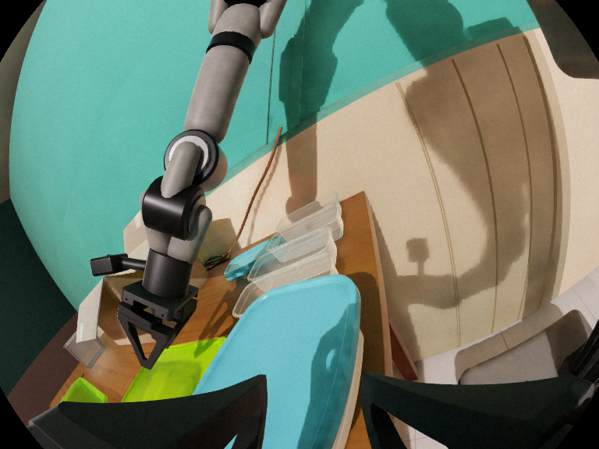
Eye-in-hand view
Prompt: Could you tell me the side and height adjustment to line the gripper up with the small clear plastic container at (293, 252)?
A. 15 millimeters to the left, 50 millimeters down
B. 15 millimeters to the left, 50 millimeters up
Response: B

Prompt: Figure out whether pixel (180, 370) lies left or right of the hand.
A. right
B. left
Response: B

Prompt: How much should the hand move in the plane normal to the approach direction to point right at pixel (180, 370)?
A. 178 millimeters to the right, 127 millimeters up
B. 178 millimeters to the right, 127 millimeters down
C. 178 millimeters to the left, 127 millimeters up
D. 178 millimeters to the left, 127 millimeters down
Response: D

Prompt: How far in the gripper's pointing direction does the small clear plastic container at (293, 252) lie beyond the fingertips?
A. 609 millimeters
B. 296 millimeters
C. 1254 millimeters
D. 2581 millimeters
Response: B

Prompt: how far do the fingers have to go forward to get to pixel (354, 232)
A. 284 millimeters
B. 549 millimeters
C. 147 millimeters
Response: A

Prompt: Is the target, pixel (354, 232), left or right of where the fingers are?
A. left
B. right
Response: B

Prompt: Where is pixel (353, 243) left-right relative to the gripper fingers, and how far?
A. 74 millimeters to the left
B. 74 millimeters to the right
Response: B

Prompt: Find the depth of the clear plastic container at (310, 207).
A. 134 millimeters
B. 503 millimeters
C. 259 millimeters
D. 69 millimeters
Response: B

